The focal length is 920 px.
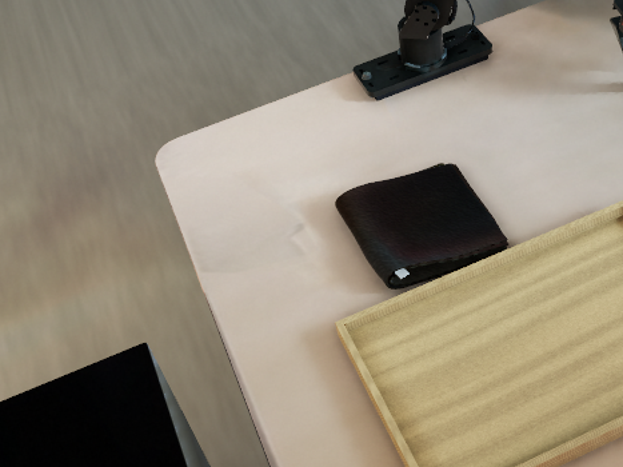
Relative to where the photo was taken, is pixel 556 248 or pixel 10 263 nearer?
pixel 556 248

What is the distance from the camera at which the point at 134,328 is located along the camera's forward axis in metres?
2.062

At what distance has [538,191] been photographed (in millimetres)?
1146

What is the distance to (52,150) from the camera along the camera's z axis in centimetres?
251.8

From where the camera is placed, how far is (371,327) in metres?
1.042

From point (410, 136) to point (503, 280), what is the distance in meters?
0.284

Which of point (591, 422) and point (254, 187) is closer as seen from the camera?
point (591, 422)

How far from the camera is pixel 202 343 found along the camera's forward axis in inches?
78.92

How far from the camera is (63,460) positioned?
1034mm

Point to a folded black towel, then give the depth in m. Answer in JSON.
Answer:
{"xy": [424, 220], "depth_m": 1.115}

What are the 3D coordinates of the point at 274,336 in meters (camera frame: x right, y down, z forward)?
(-0.043, 0.119, 1.066)

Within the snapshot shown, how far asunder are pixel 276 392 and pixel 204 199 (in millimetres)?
327

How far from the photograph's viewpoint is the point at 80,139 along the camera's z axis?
252.9 centimetres

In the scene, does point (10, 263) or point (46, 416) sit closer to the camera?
point (46, 416)

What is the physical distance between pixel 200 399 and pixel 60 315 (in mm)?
432

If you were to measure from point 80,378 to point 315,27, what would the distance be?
1.801 meters

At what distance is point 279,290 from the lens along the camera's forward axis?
111.0 centimetres

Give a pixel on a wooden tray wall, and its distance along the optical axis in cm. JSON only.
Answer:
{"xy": [548, 460], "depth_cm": 88.6}

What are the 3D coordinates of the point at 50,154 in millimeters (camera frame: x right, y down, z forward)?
(-705, -215, 2508)
